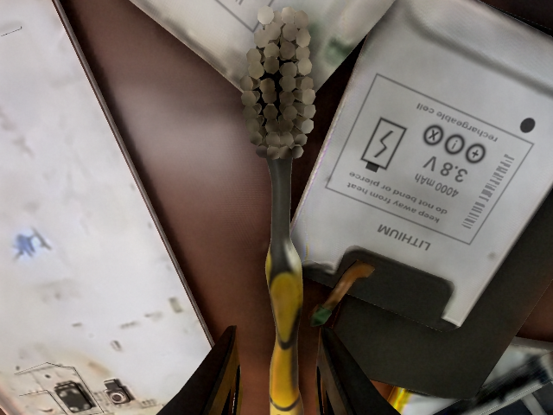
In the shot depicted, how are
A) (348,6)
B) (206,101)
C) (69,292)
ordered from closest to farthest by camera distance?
1. (348,6)
2. (206,101)
3. (69,292)

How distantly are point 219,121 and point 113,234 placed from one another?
5.8cm

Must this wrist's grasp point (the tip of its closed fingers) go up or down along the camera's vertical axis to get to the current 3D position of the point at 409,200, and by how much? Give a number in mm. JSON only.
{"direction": "up", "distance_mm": 51}

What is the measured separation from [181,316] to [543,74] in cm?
14.8

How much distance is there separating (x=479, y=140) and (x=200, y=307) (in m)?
0.118

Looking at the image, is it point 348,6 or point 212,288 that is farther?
point 212,288

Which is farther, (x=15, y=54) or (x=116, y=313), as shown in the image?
(x=116, y=313)

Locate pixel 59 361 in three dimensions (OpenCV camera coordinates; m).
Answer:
(-0.097, 0.069, 0.121)

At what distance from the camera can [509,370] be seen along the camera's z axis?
11.8cm

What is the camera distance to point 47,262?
10.5 cm

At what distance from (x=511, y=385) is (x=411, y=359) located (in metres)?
0.045

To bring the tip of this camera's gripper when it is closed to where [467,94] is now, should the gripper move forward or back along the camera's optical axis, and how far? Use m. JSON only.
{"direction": "back", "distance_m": 0.017}

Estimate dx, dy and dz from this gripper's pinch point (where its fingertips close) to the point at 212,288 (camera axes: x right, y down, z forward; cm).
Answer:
(-2.7, -1.5, 1.5)

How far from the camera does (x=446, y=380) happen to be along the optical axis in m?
0.116

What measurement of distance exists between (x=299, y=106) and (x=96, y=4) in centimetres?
7.0

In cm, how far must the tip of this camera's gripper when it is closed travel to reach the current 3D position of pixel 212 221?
5.0

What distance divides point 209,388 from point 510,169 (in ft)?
0.353

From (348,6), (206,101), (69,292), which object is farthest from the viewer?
(69,292)

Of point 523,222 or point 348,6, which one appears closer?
point 348,6

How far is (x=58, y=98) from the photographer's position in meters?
0.086

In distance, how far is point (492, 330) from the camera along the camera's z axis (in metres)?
0.109

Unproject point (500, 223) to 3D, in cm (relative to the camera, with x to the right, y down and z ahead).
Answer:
(7.5, 0.5, 9.1)

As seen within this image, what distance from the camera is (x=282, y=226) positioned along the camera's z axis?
3.22 inches

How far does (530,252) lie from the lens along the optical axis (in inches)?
3.92

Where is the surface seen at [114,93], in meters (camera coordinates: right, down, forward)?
(-0.052, -0.037, 0.088)

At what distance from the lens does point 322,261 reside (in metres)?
0.095

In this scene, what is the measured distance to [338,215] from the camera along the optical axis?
9.0cm
